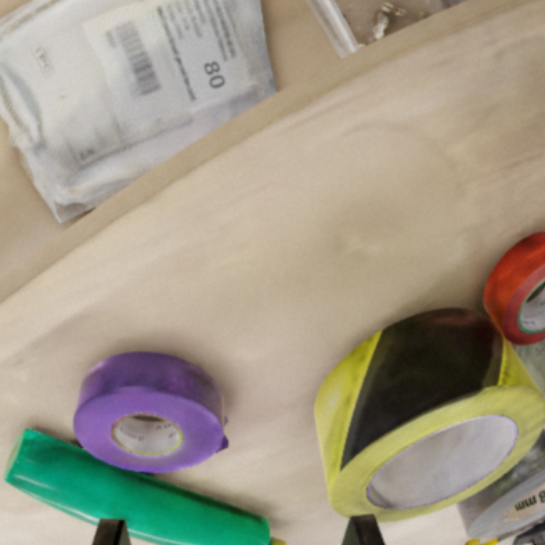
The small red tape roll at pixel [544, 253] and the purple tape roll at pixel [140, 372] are 0.178 metres apart.
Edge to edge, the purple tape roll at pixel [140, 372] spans 0.067 metres.
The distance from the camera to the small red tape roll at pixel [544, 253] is 0.144 metres.
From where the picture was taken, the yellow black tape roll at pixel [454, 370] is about 0.148 metres away.
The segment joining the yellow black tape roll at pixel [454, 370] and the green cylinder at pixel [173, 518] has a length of 0.185 metres.
